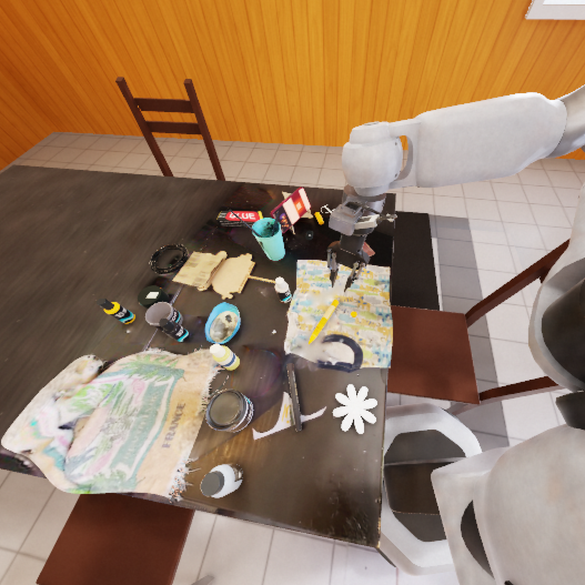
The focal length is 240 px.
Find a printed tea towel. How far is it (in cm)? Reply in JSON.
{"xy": [116, 426], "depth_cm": 51.6}
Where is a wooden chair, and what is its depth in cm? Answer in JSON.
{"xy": [420, 348], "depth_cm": 96.4}
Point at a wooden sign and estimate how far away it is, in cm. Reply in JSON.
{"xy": [220, 282], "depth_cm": 70.3}
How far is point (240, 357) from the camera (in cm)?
59.2
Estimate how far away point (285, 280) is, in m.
0.71
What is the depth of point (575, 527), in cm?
16.2
